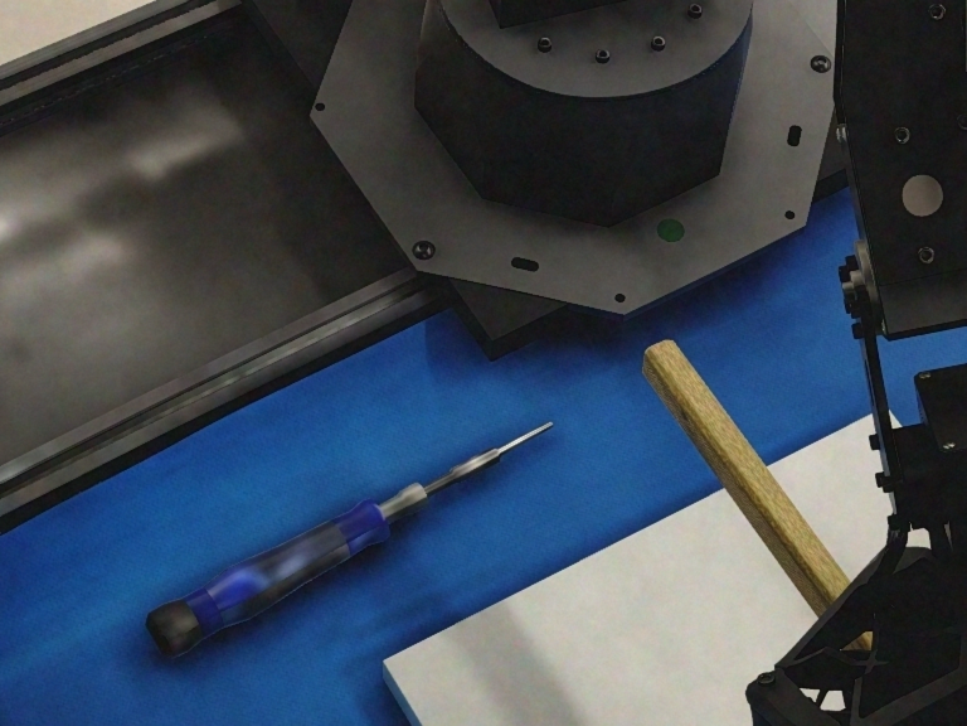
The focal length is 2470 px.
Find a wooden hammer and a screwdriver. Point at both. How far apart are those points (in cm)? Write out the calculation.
Wooden hammer: pixel (798, 566), depth ≈ 79.8 cm
Screwdriver: pixel (200, 610), depth ≈ 89.1 cm
Difference in the image plane ≈ 20.6 cm
Depth difference = 89.1 - 79.8 = 9.3 cm
Total distance = sqrt(difference in the image plane^2 + depth difference^2) = sqrt(20.6^2 + 9.3^2) = 22.6 cm
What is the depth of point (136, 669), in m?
0.899
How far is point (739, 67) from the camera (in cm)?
94.7
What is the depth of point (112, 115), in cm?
103.4
